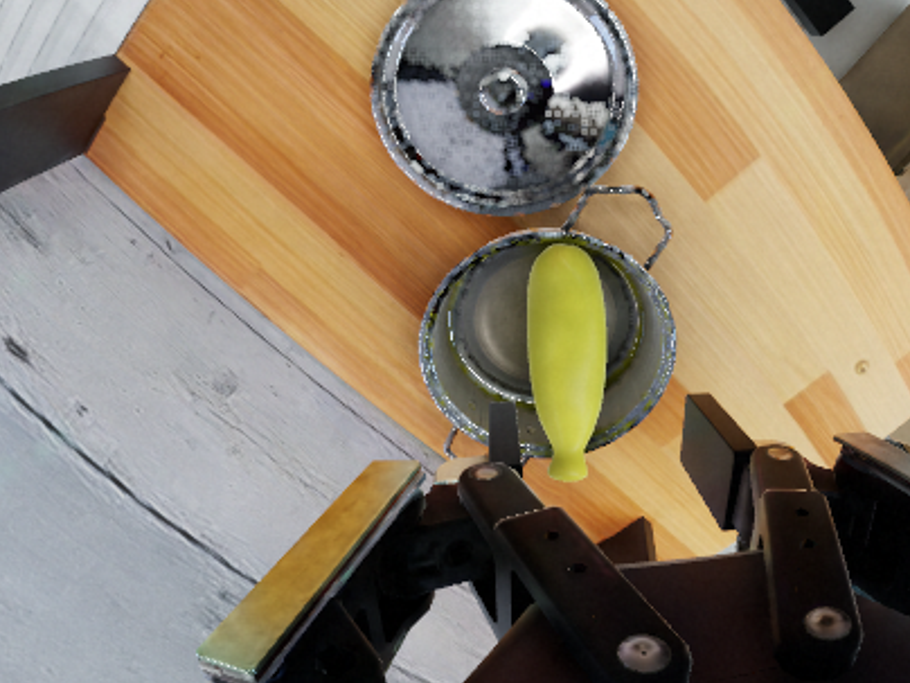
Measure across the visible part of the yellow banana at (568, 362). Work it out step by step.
Physical size ~ 3.0 cm
Endpoints: (529, 362), (605, 362)
Apparent size = 605 - 529 = 76 px
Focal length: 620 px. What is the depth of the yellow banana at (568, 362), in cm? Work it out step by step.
Distance = focal length * physical size / apparent size = 620 * 3.0 / 76 = 24.5 cm
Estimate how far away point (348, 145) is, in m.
0.226
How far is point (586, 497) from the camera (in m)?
0.313
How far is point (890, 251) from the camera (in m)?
0.240
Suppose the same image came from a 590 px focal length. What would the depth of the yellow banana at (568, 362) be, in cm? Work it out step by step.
Distance = focal length * physical size / apparent size = 590 * 3.0 / 76 = 23.3 cm
